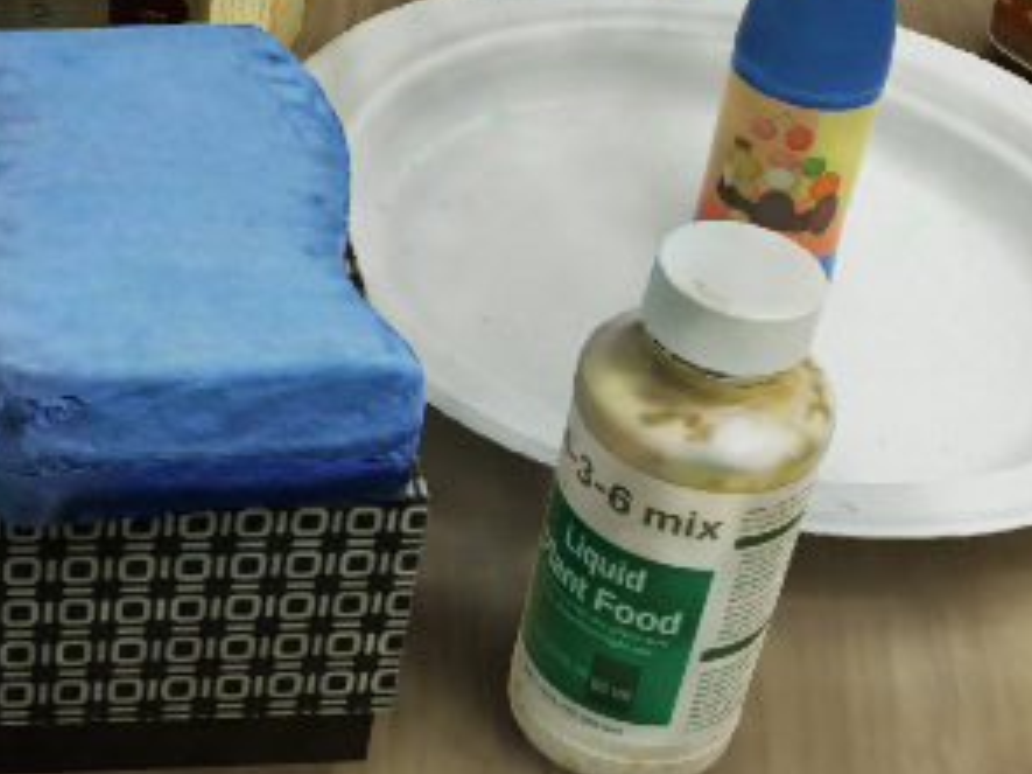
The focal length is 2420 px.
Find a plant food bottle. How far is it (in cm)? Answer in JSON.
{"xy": [676, 453], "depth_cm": 37.0}
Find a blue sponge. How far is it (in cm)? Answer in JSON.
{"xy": [218, 376], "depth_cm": 34.6}
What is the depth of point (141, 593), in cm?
37.4
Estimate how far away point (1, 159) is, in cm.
38.7
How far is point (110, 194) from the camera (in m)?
0.382
